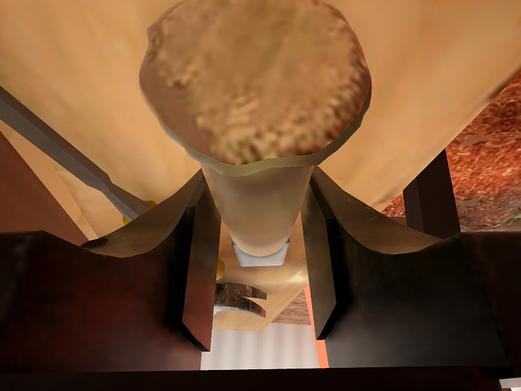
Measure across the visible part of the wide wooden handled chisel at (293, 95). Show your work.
Real size ≈ 3.7 cm
Opposite edges: (190, 156), (364, 55)
Apparent size = √((364 - 190)² + (156 - 55)²) = 201 px
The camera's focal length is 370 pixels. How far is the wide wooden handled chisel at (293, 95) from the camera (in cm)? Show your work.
Depth = focal length · real size / apparent size = 370 · 3.7 / 201 = 6.8 cm
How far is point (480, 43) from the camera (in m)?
0.10
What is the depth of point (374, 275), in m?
0.06
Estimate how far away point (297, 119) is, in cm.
6.4
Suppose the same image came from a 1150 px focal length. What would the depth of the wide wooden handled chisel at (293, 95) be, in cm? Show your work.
Depth = focal length · real size / apparent size = 1150 · 3.7 / 201 = 21.2 cm
